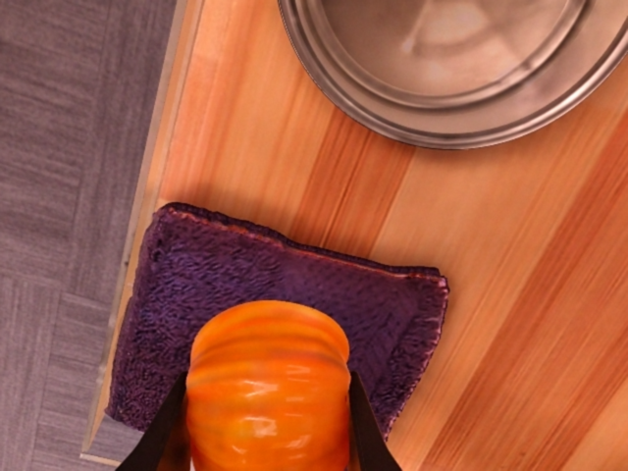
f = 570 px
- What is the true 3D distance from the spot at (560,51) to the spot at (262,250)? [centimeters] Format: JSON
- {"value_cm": 11.4}
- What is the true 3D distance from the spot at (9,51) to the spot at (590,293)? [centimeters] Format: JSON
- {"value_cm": 71.4}
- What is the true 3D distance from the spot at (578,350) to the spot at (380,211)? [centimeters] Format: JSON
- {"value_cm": 10.3}
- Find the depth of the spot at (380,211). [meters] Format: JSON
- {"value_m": 0.204}
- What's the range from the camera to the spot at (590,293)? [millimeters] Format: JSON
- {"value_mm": 219}
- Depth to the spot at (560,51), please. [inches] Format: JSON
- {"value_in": 6.9}
